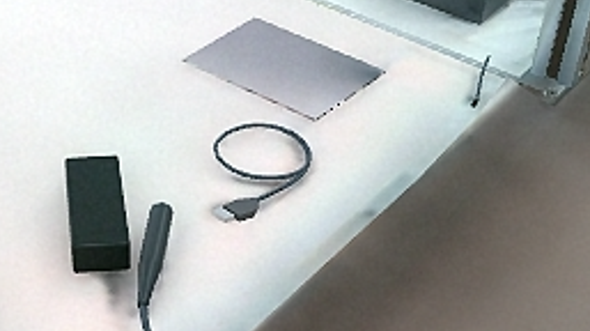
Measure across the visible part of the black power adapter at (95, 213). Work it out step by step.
Actual size: about 4.4 cm
Endpoints: (69, 216), (125, 211)
Size in the image = sqrt((125 - 69)^2 + (216 - 211)^2) = 56 px
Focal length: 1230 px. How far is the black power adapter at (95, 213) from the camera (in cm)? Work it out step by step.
Depth = focal length * actual size / size in the image = 1230 * 4.4 / 56 = 96.6 cm
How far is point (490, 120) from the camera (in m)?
1.053
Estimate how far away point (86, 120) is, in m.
1.090
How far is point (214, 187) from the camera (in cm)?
101.4
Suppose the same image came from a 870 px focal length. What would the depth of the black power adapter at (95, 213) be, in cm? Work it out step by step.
Depth = focal length * actual size / size in the image = 870 * 4.4 / 56 = 68.4 cm
